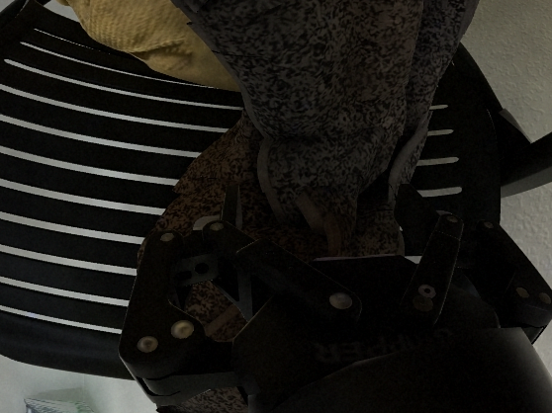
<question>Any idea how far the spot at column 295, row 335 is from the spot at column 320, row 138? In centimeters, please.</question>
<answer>11.9 centimeters</answer>
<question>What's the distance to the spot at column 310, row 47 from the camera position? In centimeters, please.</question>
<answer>12.9 centimeters</answer>
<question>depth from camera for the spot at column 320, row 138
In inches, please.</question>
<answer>6.5 inches</answer>
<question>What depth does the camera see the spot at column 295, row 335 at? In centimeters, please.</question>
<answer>7.2 centimeters</answer>
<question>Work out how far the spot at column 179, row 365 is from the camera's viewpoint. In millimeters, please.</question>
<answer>66 millimeters</answer>
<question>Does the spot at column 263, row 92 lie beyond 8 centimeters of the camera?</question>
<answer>Yes</answer>
